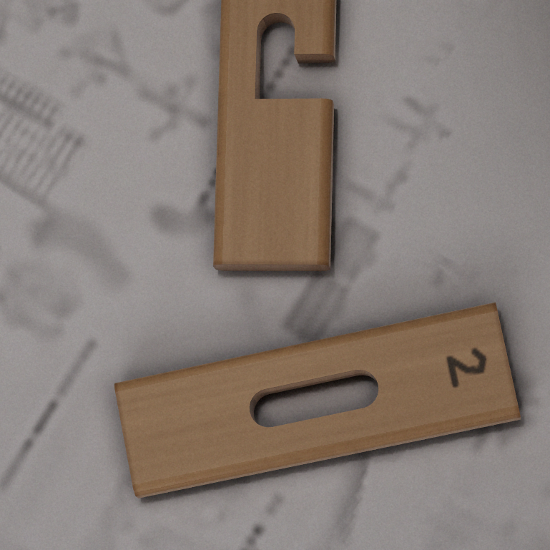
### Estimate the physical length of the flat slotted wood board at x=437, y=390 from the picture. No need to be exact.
Probably 9 cm.

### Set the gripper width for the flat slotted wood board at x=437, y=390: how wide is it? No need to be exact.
My estimate is 3 cm.

